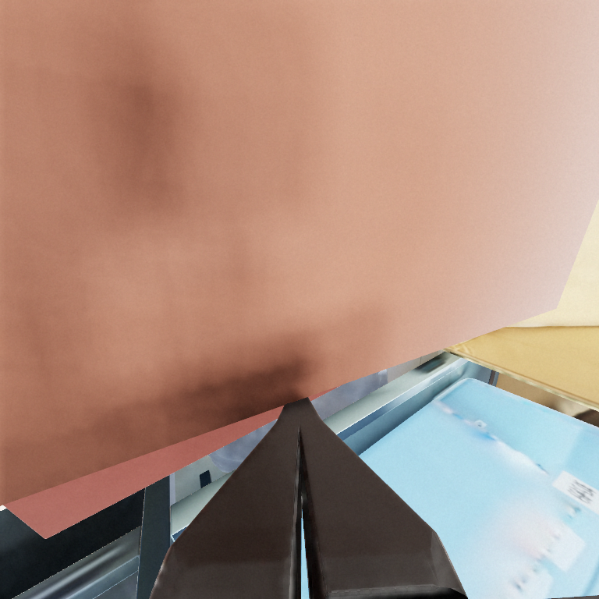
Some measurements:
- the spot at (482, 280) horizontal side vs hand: right
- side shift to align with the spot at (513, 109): 8.4 centimeters right
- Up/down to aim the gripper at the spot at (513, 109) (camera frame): up
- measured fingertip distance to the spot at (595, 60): 19.9 centimeters
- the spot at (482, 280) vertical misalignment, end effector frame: 5.1 centimeters up
